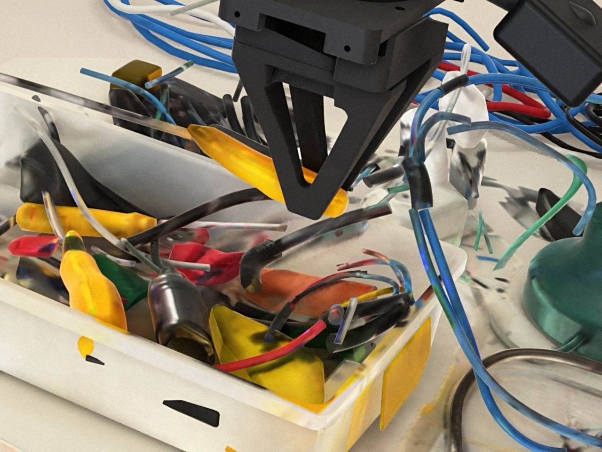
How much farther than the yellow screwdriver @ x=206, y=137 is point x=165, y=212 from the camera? 11.9 cm
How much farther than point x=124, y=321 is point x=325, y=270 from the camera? 10.0 cm
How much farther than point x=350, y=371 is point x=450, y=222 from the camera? 10.4 cm
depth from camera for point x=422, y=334 63.3 cm
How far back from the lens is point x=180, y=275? 63.7 cm
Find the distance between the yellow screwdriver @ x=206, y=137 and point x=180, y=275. 6.5 cm
